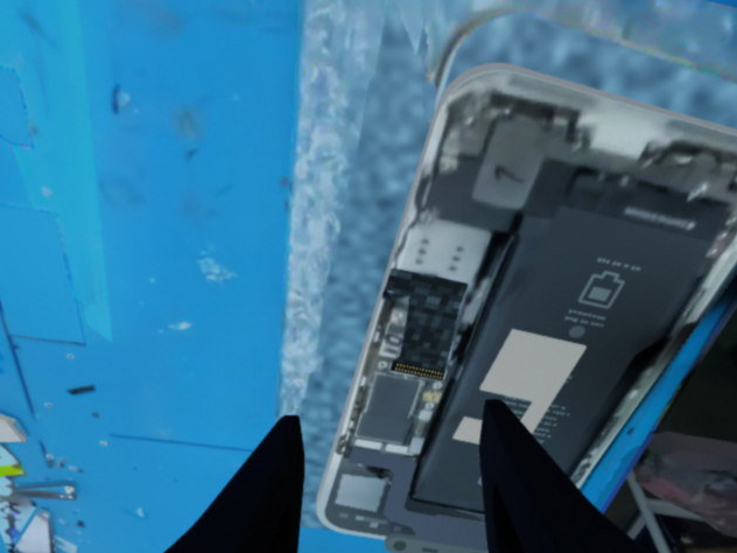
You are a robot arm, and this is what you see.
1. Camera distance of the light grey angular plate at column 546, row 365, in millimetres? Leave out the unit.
130
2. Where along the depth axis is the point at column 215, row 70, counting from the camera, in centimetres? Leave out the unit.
11.0
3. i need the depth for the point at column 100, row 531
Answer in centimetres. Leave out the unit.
19.9
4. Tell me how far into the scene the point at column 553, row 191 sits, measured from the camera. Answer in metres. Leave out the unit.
0.108
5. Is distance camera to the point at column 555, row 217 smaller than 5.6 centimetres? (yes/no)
no
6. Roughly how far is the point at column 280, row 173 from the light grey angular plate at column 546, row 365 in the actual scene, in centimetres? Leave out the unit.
7.5
